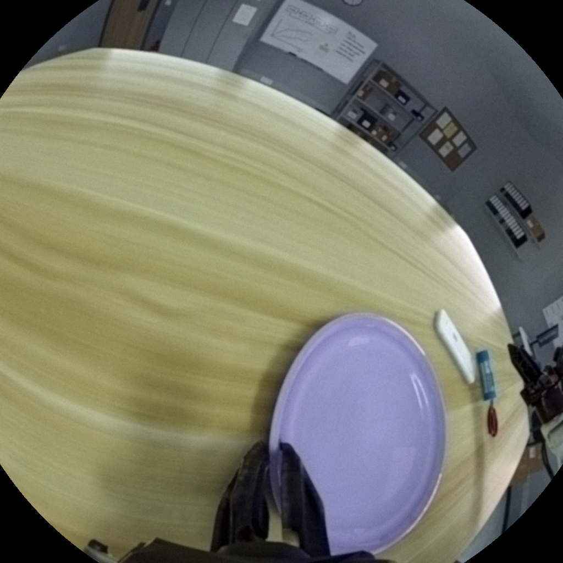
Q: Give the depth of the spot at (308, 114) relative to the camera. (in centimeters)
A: 57.4 centimetres
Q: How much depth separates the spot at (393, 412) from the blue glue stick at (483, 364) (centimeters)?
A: 13.5 centimetres
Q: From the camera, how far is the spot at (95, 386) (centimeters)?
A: 8.5 centimetres
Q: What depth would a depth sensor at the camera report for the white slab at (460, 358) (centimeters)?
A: 25.3 centimetres
